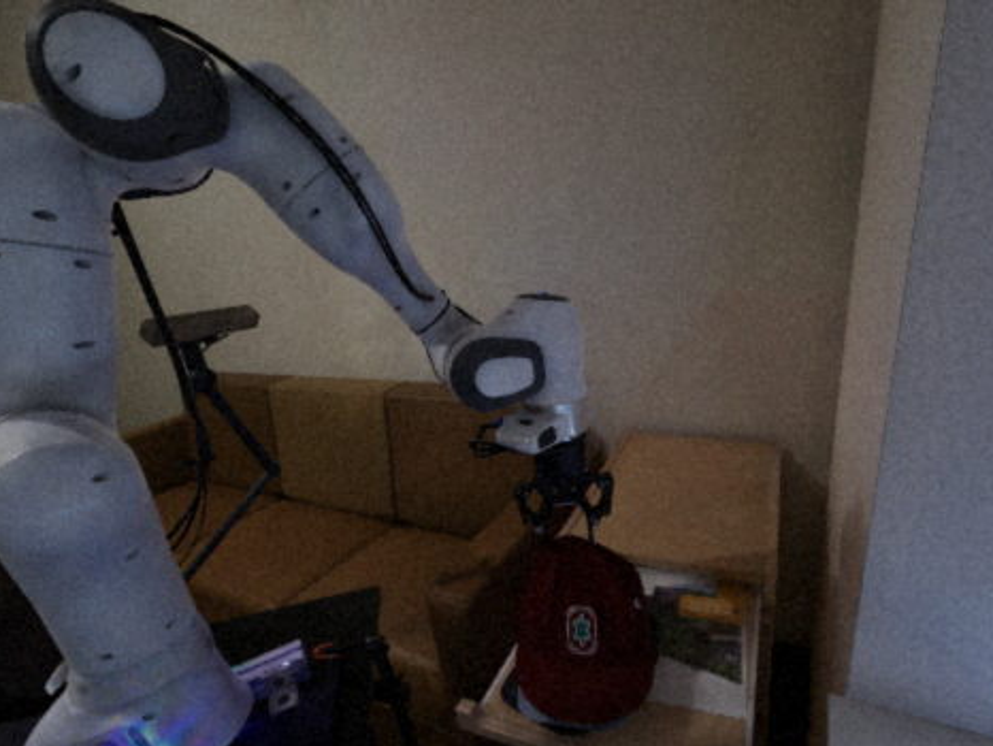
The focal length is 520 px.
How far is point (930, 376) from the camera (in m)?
0.435
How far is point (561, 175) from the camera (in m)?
1.286
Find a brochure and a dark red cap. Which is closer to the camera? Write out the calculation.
Brochure: pixel (717, 657), depth ≈ 75.2 cm
Dark red cap: pixel (606, 663), depth ≈ 67.6 cm
Comparison: 67.6 < 75.2
Closer: dark red cap
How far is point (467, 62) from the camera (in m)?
1.286
